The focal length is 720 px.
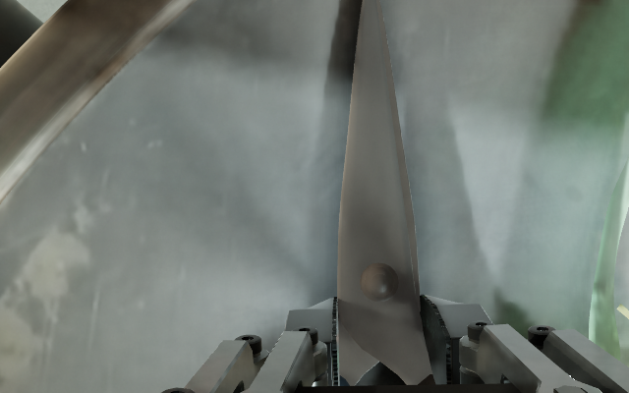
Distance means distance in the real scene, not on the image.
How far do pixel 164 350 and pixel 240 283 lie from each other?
33mm

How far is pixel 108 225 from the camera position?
9.53 inches

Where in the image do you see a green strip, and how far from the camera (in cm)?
[603, 317], 21.6 cm

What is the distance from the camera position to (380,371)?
0.763ft

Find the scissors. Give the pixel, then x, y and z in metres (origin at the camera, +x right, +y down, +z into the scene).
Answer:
(366, 266), at (0.016, 0.022, 0.225)

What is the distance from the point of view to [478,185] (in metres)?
0.24

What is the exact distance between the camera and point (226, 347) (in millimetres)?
147

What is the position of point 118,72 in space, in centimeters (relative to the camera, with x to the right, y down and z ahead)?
(-6.7, -4.3, 24.8)

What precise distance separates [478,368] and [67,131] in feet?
0.53

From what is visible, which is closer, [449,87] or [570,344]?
[570,344]

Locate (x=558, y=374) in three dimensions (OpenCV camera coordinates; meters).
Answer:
(0.043, 0.031, 0.127)

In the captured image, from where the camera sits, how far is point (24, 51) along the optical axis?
0.24 m

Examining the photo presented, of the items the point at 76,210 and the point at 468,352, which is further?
the point at 76,210

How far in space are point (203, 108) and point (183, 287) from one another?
0.06 m

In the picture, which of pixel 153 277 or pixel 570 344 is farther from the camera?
pixel 153 277

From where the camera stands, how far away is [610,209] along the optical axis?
0.709ft

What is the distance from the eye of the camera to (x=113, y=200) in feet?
0.80

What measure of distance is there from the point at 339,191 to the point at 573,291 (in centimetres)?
8.2

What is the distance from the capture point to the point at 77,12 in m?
0.24
